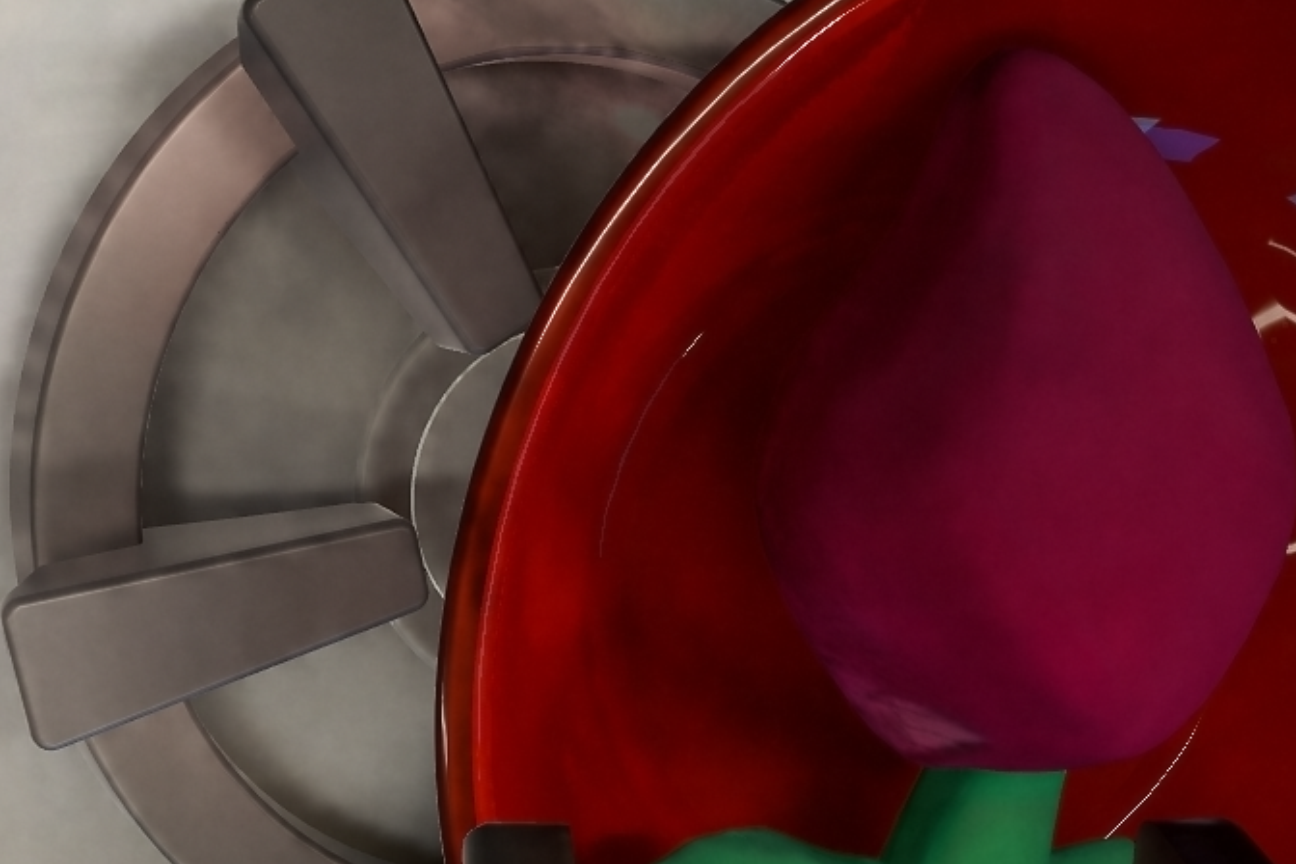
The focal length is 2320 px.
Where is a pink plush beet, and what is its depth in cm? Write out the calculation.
Pixel: (980, 608)
Edges: (752, 516), (1232, 667)
Size in pixels = √((1232 − 752)² + (667 − 516)²) = 503 px
True size ≈ 5.3 cm
Distance = focal length × true size / size in pixels = 2320 × 5.3 / 503 = 24.4 cm
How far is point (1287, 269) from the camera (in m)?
0.28
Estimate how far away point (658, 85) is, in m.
0.29
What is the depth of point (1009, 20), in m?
0.24
